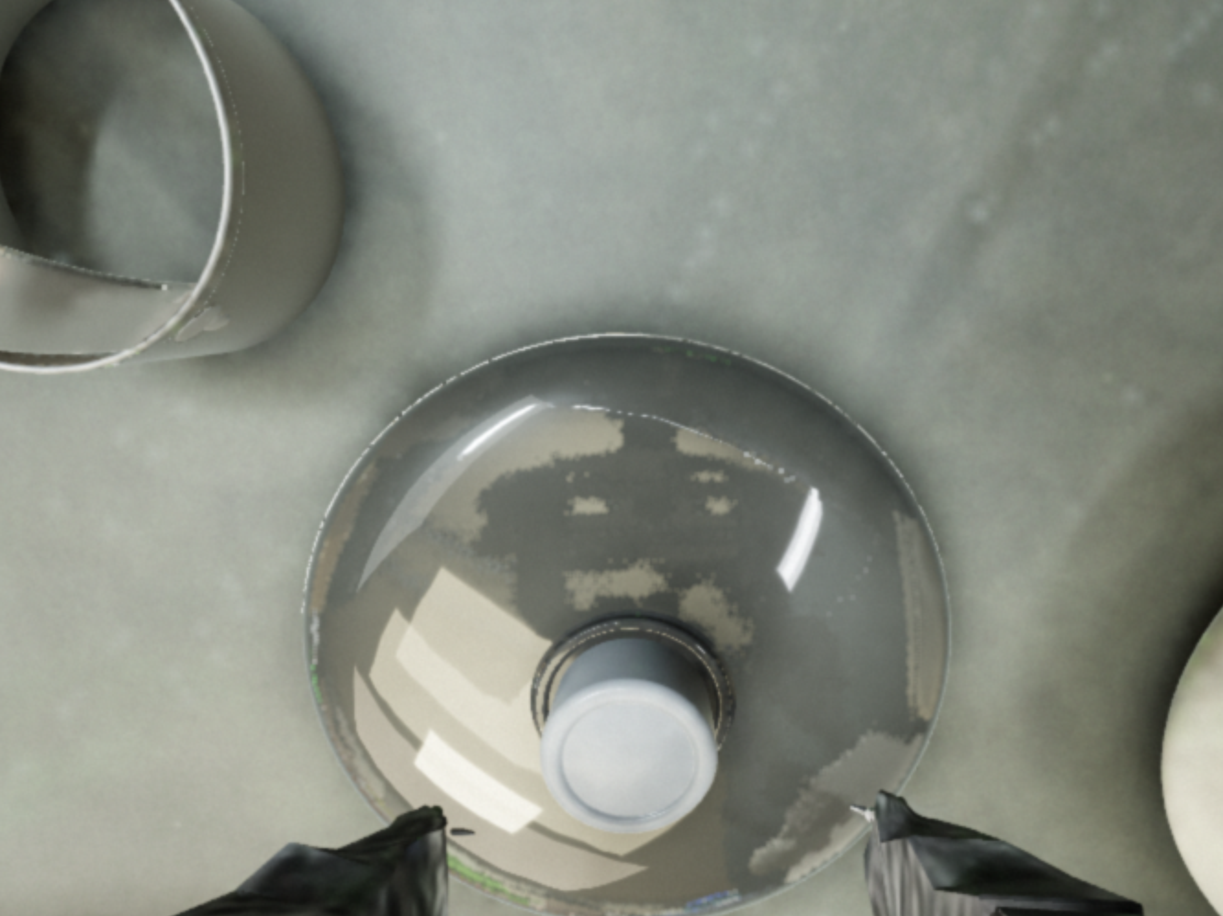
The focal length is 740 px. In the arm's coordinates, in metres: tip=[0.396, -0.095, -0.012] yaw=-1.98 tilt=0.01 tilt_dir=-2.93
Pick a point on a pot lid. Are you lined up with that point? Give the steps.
Pot lid: at (636, 694)
Going straight down, the gripper lands at: (663, 743)
Offset right in the image ≈ -0.004 m
Offset up in the image ≈ 0.007 m
Image right, in the arm's axes = (cos(yaw), sin(yaw)) = (cos(-1.98), sin(-1.98)) = (-0.398, -0.917)
Image up, in the arm's axes = (-sin(yaw), cos(yaw)) = (0.917, -0.398)
Move = offset right × image right + offset up × image up = -0.004 × (-0.398, -0.917) + 0.007 × (0.917, -0.398) = (0.008, 0.001) m
Target = tip + move = (0.396, -0.095) + (0.008, 0.001) = (0.404, -0.094) m
Distance to move = √(0.008² + 0.001²) = 0.008 m
Lined up (within 0.02 m)? 0.008 < 0.02, so yes
